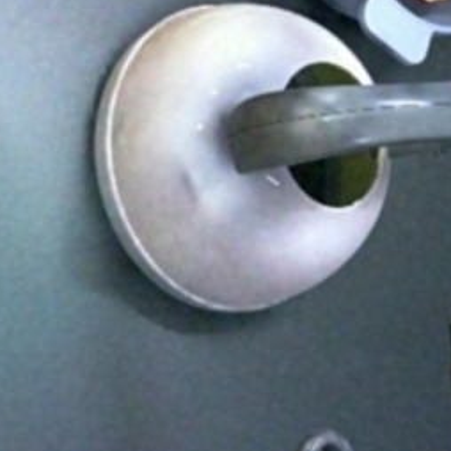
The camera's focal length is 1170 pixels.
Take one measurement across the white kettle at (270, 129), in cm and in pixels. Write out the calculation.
Actual size ≈ 11.5 cm
Opposite edges: (173, 14), (364, 239)
Apparent size = √((364 − 173)² + (239 − 14)²) = 295 px
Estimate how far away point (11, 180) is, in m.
0.43
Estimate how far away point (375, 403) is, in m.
0.53
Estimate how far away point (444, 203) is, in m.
0.58
